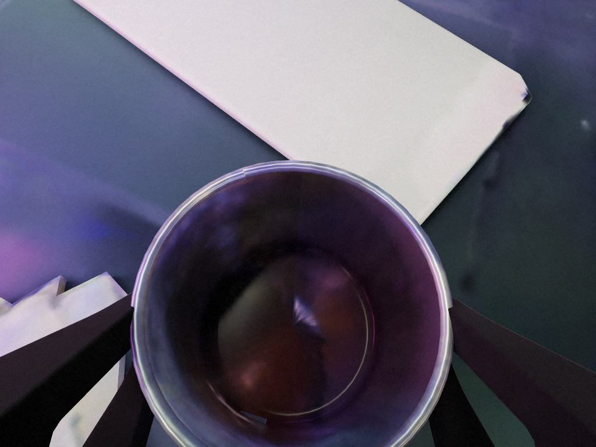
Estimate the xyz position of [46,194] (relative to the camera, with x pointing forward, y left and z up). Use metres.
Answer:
(0.218, 0.159, 0.018)

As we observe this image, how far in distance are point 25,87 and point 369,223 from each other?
280 mm

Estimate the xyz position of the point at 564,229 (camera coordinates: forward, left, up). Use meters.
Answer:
(0.220, -0.170, -0.004)

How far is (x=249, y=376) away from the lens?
133mm

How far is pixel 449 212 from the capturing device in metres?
0.22

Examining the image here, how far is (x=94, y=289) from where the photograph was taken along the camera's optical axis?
184 millimetres

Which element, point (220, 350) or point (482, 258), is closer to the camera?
point (220, 350)

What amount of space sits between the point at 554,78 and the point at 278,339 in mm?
299

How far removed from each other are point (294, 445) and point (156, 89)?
24.9 cm

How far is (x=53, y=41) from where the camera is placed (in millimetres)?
272

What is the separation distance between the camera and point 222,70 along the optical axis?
249 mm

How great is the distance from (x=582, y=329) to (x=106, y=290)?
26.6 centimetres

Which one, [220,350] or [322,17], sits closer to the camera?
[220,350]

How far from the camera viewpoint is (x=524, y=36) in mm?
292

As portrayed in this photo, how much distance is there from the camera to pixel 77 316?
0.576 ft

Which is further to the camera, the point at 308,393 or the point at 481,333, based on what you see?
the point at 308,393

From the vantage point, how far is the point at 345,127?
231mm
